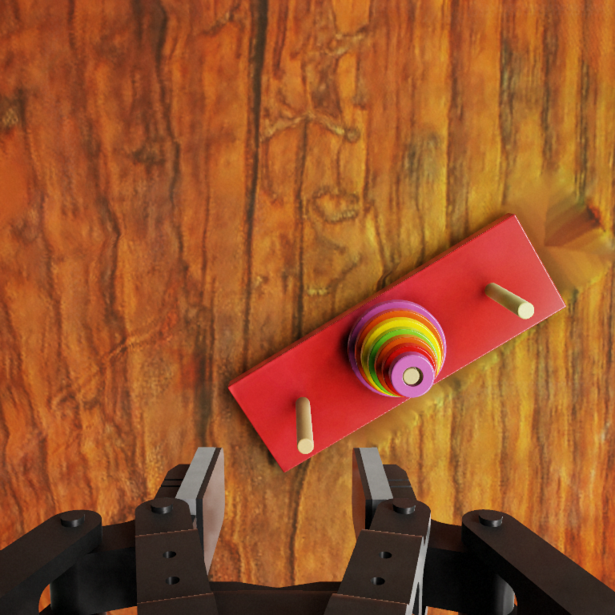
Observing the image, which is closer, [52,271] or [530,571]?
[530,571]

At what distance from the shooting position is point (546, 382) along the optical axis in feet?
1.34

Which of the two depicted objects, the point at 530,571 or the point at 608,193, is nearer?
the point at 530,571

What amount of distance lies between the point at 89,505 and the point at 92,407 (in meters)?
0.06

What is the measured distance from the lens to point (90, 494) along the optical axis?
41.6 centimetres

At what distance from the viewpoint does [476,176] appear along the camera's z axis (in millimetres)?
387

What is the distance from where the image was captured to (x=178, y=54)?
37.4 centimetres

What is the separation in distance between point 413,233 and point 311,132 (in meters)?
0.08

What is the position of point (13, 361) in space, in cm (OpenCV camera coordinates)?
(-16.4, 3.0, 40.2)

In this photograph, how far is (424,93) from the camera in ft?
1.24

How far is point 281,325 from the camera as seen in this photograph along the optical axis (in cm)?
40.0

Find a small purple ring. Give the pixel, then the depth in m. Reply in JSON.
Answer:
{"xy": [422, 383], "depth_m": 0.332}

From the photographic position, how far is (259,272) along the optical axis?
39.4 cm

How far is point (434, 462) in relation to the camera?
0.41 meters

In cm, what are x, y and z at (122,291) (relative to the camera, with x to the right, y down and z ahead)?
(-10.2, -0.9, 39.6)

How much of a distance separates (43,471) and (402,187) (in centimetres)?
25.8

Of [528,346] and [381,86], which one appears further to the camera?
[528,346]

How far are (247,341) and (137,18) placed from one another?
0.18 meters
